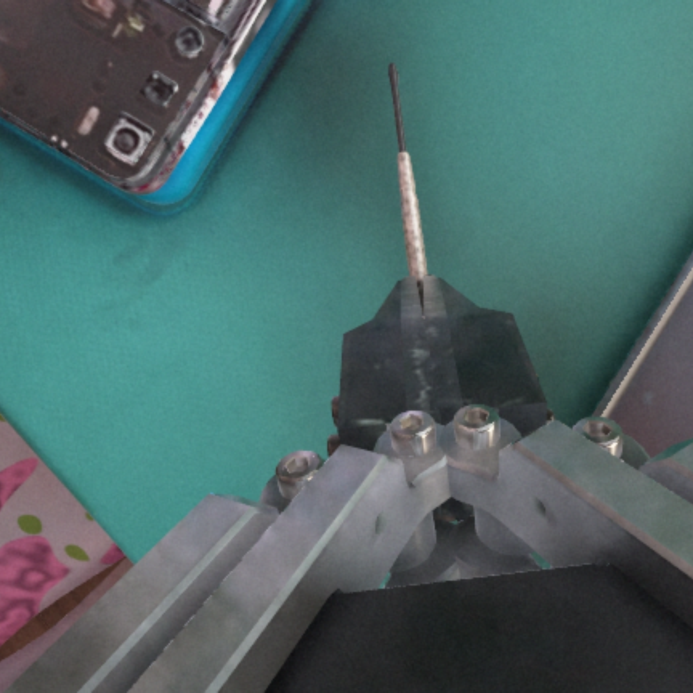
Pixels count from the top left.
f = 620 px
Query: sideways and vertical correction to aim the gripper at the blue phone cover @ 217,119? Reply in plain English.
Result: 0.05 m left and 0.03 m up in the end effector's frame.
Query: Tell me the along-axis distance from the gripper's tips to the blue phone cover @ 217,119. Tell me briefly.
Result: It's 0.05 m.
